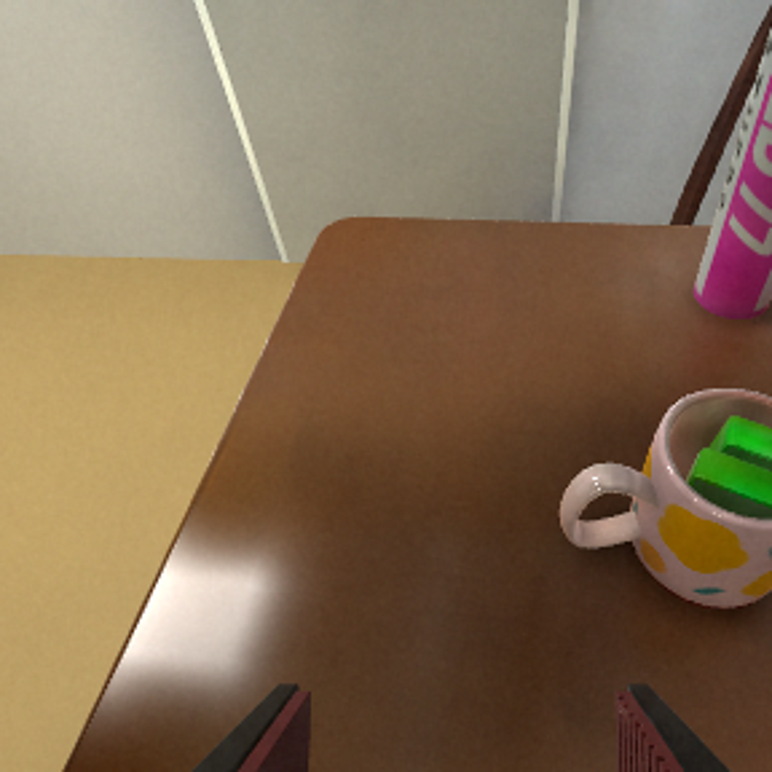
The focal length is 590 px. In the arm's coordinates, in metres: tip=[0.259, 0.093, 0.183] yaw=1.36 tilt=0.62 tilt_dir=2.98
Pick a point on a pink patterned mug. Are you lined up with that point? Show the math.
Pink patterned mug: pixel (722, 574)
Spot straight below the gripper: below the image
Error right in the image ≈ 0.137 m
Error up in the image ≈ 0.111 m
Image right, in the arm's axes = (cos(yaw), sin(yaw)) = (cos(1.36), sin(1.36)) = (0.209, 0.978)
Image up, in the arm's axes = (-sin(yaw), cos(yaw)) = (-0.978, 0.209)
Move = error right · image right + error up · image up = 0.137 · (0.209, 0.978) + 0.111 · (-0.978, 0.209) = (-0.080, 0.157) m
New position = tip + move = (0.259, 0.093) + (-0.080, 0.157) = (0.179, 0.250) m
Length of the move = √((-0.080)² + 0.157²) = 0.176 m
Lined up (within 0.02 m)? 0.176 ≥ 0.02, so no
